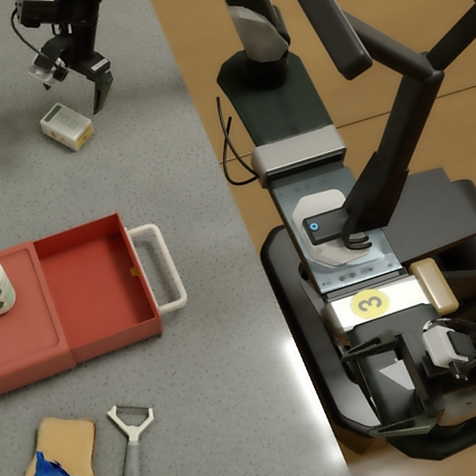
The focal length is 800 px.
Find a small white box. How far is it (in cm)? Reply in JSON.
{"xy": [77, 133], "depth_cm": 137.2}
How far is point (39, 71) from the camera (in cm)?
121.1
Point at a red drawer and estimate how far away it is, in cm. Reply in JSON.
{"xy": [81, 309], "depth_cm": 123.6}
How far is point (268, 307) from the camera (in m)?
1.233
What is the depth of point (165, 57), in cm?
149.5
